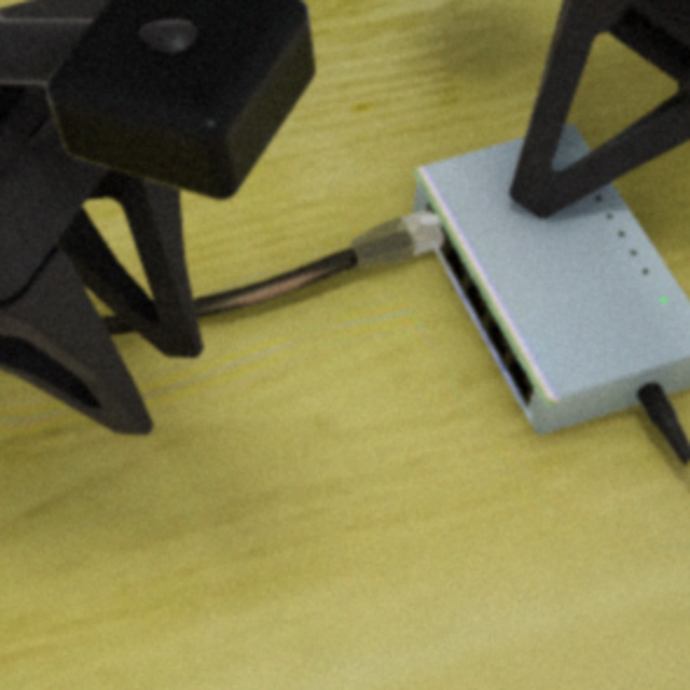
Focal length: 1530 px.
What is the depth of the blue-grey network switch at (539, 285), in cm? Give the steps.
Real size ≈ 6.2 cm
Opposite edges: (474, 322), (642, 229)
Apparent size = √((642 - 474)² + (322 - 229)²) = 192 px
Depth = focal length × real size / apparent size = 1530 × 6.2 / 192 = 49.4 cm
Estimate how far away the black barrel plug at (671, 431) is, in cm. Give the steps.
Real size ≈ 2.8 cm
Opposite edges: (645, 385), (688, 460)
Apparent size = √((688 - 645)² + (460 - 385)²) = 86 px
Depth = focal length × real size / apparent size = 1530 × 2.8 / 86 = 49.8 cm
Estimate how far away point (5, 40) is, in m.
0.33
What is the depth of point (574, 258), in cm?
49.7
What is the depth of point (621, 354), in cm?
47.7
